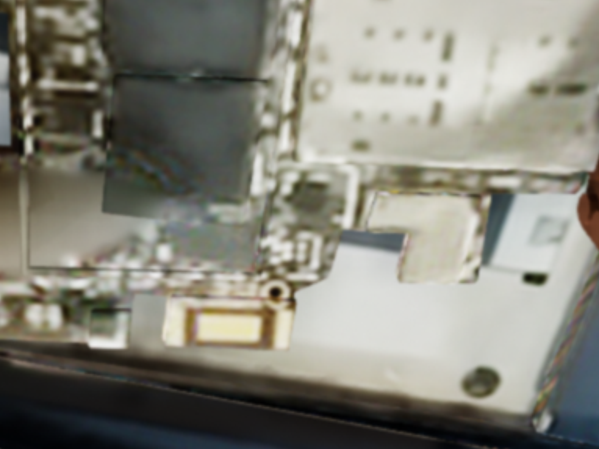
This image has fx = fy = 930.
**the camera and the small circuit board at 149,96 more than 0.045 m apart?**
yes

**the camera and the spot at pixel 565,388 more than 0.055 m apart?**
yes

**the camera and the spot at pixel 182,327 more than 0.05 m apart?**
yes

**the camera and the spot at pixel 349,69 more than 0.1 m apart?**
no

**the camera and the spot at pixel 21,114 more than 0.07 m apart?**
yes

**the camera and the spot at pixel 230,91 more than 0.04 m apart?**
yes

